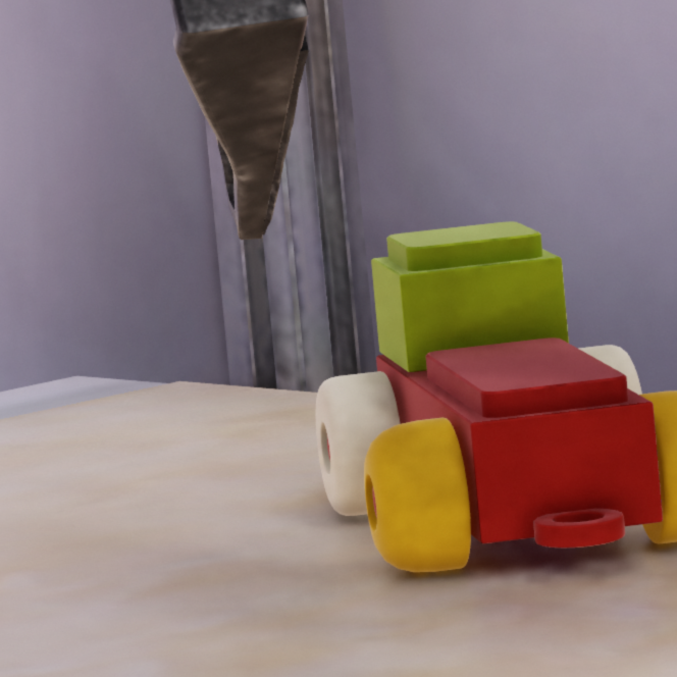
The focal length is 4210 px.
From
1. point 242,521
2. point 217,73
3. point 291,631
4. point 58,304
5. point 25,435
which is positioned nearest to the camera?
point 217,73

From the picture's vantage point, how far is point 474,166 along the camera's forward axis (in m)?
1.03

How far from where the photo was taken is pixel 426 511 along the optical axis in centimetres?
74.3

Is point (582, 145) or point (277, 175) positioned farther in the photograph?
point (582, 145)

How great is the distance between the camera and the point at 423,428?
0.75 metres

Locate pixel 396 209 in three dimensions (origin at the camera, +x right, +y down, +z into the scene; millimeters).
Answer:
(14, -32, 1059)

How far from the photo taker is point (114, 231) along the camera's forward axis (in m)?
1.06

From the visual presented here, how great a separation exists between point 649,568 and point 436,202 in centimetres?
31.5

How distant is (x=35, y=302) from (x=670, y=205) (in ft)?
0.54

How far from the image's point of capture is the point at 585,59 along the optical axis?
1.00 m

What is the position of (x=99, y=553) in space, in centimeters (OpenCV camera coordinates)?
(-4.6, 4.1, 80.6)

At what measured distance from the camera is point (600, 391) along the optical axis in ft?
2.45

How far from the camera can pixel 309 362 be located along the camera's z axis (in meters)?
1.06

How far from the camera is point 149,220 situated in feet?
3.50

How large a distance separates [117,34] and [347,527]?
0.916 ft

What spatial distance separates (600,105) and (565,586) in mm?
282
